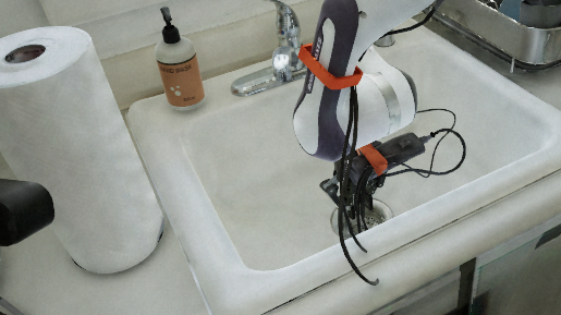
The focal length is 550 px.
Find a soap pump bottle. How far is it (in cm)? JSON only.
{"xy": [175, 75], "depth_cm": 92.0}
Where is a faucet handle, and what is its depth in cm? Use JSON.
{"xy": [293, 28], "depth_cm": 97.4}
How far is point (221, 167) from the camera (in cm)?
103.3
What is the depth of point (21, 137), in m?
0.564
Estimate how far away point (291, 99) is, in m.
1.029
